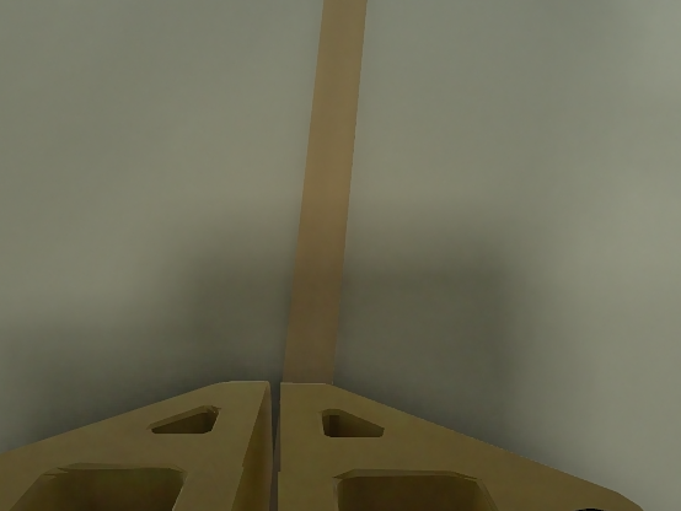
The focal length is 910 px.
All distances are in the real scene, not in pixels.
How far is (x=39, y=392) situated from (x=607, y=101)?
7.5 cm

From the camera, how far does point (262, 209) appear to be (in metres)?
0.107

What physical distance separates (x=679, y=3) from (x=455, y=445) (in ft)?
0.239

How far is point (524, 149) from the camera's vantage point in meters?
0.110

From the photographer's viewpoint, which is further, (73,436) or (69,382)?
(69,382)

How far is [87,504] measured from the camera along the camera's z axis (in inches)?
2.82

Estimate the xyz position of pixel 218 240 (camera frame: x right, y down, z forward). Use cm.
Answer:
(-1.4, -0.2, 10.6)

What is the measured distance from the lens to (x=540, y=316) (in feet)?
0.338

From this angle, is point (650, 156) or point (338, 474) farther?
point (650, 156)

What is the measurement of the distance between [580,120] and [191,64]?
0.160ft

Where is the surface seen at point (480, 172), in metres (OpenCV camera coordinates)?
(0.017, -0.010, 0.109)

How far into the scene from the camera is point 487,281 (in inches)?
4.11

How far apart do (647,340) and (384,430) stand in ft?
0.132

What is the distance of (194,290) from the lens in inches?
4.09

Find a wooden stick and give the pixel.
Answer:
(339,62)

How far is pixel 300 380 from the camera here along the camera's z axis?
100 millimetres

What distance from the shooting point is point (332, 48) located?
0.374ft
